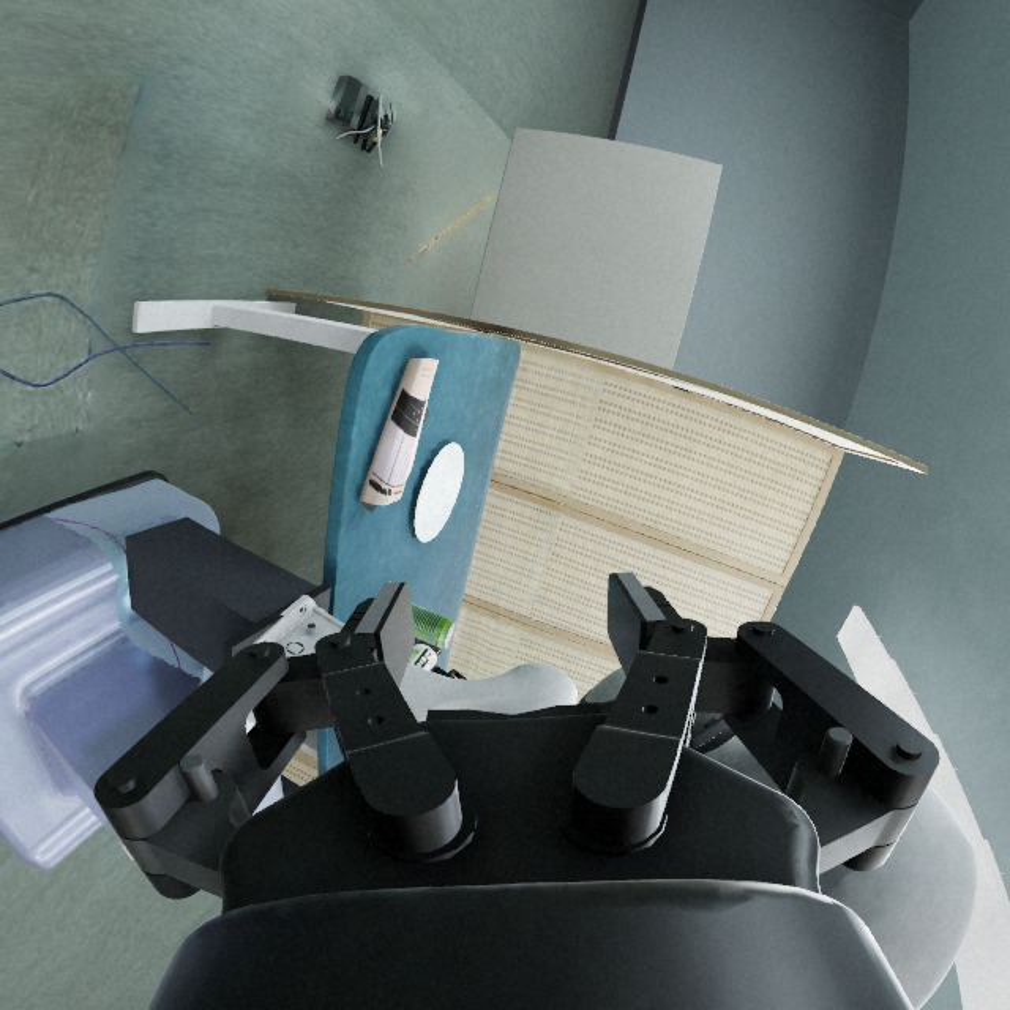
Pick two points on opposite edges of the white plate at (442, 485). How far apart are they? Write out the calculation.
Real size ≈ 20.1 cm
Edge pixels: (423, 540), (455, 443)
Apparent size = √((455 − 423)² + (540 − 443)²) = 102 px
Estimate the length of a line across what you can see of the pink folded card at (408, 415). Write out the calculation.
Real size ≈ 22.2 cm
Edge pixels: (378, 504), (428, 358)
Apparent size = √((428 − 378)² + (504 − 358)²) = 154 px
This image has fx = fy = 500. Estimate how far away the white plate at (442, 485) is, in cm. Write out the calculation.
Distance from the camera = focal length × real size / apparent size = 500 × 20.1 / 102 = 98.5 cm
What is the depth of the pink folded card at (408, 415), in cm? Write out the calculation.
Distance from the camera = focal length × real size / apparent size = 500 × 22.2 / 154 = 72.1 cm
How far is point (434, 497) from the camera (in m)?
0.998
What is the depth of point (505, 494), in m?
1.718
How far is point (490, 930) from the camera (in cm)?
2.0
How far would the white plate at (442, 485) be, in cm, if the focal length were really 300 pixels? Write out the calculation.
Distance from the camera = focal length × real size / apparent size = 300 × 20.1 / 102 = 59.1 cm
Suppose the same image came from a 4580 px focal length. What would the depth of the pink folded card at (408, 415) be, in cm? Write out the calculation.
Distance from the camera = focal length × real size / apparent size = 4580 × 22.2 / 154 = 660.2 cm
